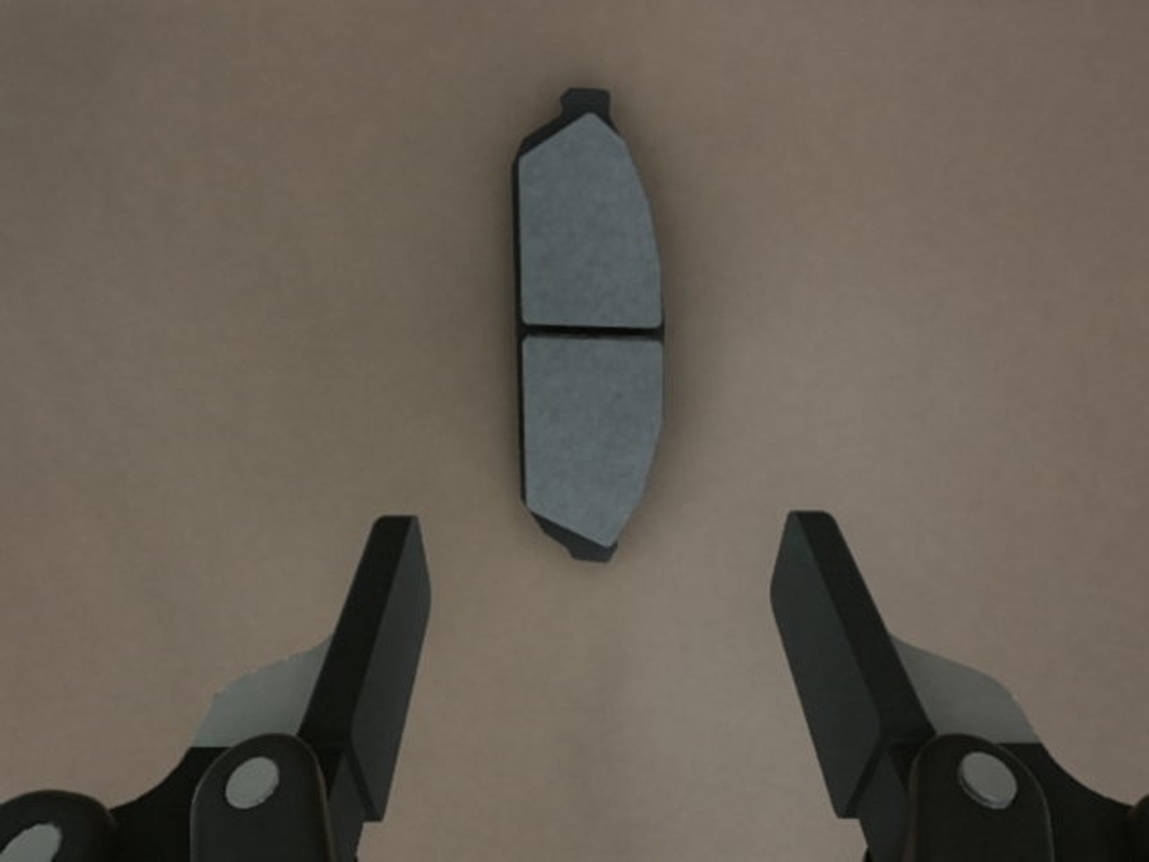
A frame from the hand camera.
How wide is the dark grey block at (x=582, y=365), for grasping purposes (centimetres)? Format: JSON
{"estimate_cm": 3.8}
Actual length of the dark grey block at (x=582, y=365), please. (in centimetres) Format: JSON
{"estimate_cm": 11.8}
